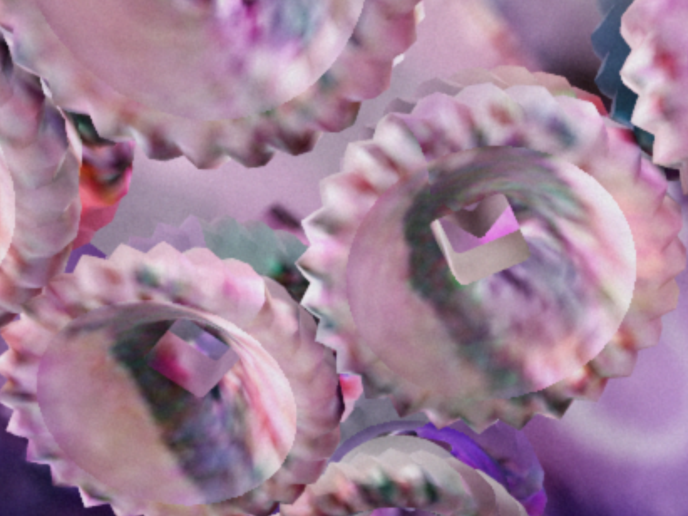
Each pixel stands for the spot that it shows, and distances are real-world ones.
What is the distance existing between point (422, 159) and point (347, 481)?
0.215ft

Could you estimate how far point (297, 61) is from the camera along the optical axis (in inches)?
4.07

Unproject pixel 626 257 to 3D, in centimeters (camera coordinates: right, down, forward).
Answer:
(4.5, 0.0, 11.1)

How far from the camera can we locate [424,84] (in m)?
0.13

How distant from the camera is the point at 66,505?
150 mm

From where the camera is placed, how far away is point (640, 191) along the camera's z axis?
0.10m

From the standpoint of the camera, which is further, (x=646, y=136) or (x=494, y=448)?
(x=494, y=448)

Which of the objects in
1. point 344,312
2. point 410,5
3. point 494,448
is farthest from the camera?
point 494,448

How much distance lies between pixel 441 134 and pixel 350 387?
0.07m

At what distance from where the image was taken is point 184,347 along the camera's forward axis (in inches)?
6.19

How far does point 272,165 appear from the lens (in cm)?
16.9

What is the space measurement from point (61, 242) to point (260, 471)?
2.19 inches

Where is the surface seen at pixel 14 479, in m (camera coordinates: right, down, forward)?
(-0.065, 0.044, 0.145)

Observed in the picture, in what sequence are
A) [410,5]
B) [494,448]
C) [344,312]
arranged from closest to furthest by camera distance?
1. [410,5]
2. [344,312]
3. [494,448]

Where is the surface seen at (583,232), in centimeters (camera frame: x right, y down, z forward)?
(3.9, -0.4, 11.5)

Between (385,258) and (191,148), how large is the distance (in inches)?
1.41

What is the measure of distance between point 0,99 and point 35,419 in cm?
5.8

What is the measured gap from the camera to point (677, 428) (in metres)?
0.17

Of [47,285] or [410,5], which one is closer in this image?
[410,5]

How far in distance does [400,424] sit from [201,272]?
7.1cm

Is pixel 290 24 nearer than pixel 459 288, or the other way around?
pixel 290 24

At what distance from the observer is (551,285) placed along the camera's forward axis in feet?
0.41

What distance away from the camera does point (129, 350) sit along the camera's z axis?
0.463ft
